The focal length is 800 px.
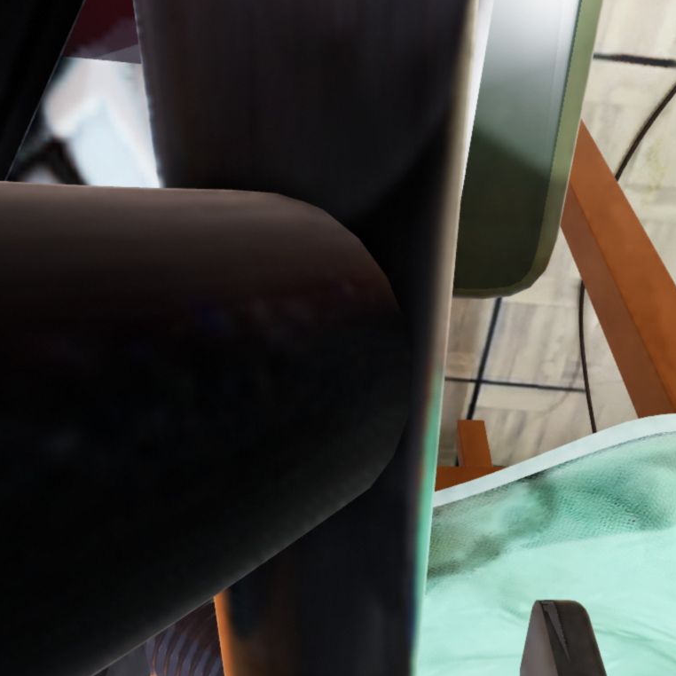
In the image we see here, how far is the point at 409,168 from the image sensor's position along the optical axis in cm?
7.3

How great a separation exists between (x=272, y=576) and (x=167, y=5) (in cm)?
6.2

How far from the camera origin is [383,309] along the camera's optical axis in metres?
0.066

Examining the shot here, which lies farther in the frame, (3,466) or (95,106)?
(95,106)

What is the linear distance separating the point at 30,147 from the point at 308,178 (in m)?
0.149

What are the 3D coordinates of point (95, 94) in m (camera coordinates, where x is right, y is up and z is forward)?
(-0.056, 0.055, 0.192)

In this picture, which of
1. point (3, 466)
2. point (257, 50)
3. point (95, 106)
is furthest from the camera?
point (95, 106)

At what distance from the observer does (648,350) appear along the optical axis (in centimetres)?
46.4

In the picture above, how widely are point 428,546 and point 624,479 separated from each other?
0.542ft

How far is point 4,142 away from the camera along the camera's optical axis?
7.03 inches

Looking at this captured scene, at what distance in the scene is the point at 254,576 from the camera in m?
0.097

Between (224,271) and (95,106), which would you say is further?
(95,106)

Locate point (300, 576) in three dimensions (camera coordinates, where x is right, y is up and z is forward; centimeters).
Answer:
(-0.5, -2.9, 9.4)

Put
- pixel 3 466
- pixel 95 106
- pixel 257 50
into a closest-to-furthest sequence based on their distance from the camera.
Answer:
pixel 3 466
pixel 257 50
pixel 95 106

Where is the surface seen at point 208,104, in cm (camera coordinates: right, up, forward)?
(-1.1, 1.9, 7.0)

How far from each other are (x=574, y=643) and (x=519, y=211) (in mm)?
356

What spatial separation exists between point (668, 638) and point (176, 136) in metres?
0.303

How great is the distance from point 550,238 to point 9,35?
331mm

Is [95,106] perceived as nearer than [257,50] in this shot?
No

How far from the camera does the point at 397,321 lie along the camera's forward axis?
68 mm

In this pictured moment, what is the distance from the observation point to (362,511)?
91 millimetres

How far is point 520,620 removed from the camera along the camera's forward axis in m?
0.302

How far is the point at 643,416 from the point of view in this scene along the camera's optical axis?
1.519 ft
